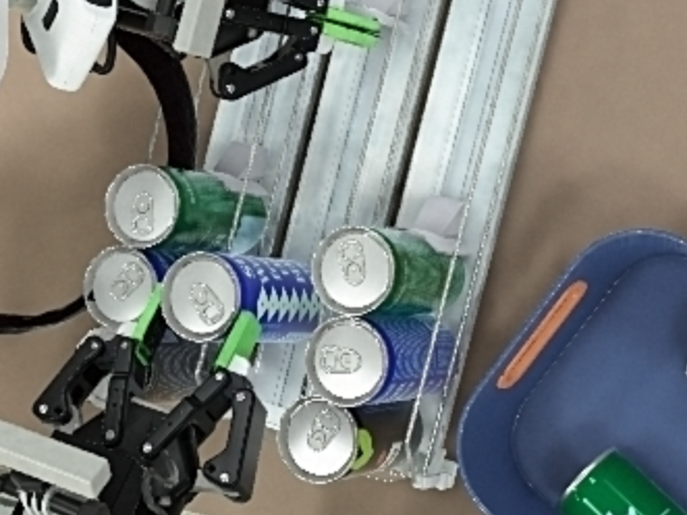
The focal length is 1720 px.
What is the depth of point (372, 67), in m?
1.146
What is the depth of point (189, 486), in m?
0.955
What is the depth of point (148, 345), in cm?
101.3
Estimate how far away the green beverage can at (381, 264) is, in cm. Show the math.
Real size ≈ 5.1 cm
Edge pixels: (381, 228), (381, 315)
Size in pixels = 315 - 228 = 87 px
Depth = focal length · real size / size in pixels = 1720 · 5.1 / 87 = 100.8 cm
